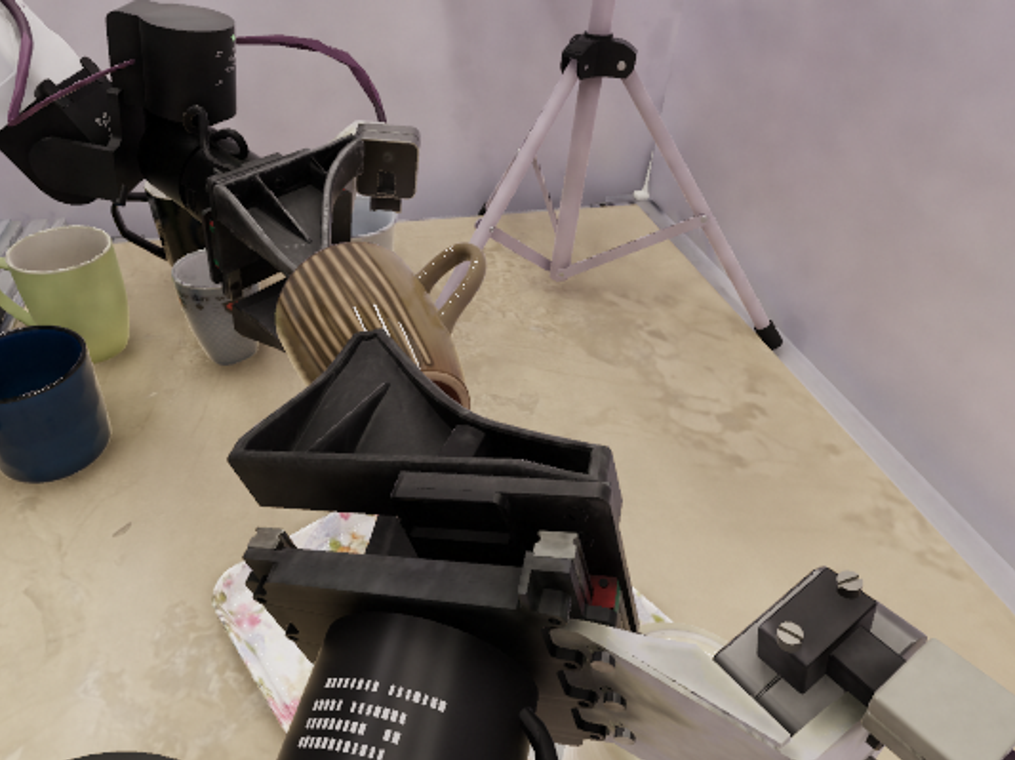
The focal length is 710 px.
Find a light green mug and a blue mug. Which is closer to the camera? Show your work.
Light green mug: at (44, 273), depth ≈ 56.0 cm
Blue mug: at (59, 399), depth ≈ 48.5 cm
Depths: 48.5 < 56.0
Closer: blue mug
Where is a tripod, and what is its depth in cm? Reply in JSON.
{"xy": [619, 60], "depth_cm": 58.8}
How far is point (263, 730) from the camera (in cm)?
38.5
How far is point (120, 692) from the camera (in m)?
0.401
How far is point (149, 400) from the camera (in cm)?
59.8
